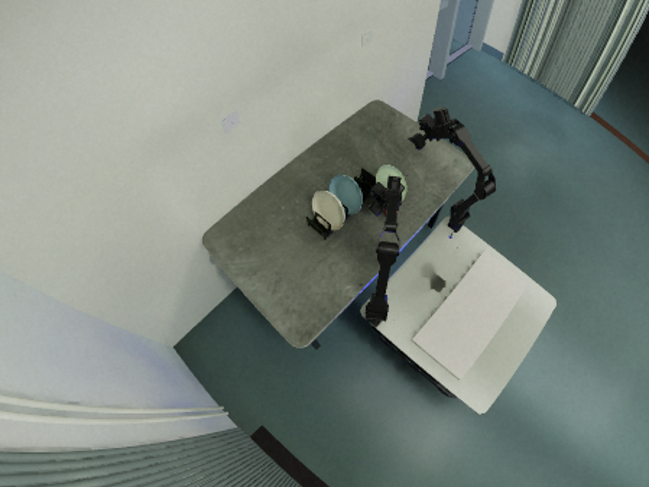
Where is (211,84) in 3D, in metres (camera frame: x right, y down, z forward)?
(-0.426, -0.574, 1.104)

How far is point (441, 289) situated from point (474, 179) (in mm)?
1514

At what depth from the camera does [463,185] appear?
2.546 metres

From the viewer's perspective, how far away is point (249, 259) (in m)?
1.582

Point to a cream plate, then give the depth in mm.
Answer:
[321, 201], 1579 mm

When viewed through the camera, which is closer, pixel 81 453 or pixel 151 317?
pixel 81 453

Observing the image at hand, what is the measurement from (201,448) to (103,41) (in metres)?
1.561

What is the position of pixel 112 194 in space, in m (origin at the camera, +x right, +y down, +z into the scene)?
(-0.796, -0.166, 1.085)

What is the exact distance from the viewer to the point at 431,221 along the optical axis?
7.666 feet

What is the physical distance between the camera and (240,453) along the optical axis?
1551 millimetres

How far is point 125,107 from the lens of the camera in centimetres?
90.6

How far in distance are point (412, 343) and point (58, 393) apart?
1.333m

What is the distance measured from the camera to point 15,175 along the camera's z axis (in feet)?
2.369

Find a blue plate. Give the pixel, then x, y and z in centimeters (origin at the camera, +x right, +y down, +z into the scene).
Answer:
(343, 182), at (8.8, -28.7, 158.1)

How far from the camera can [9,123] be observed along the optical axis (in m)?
0.618

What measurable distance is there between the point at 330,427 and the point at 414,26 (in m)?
2.516

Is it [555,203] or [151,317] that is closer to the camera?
[151,317]

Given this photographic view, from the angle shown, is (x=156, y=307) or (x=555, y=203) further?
(x=555, y=203)

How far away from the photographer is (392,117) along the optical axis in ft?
6.264
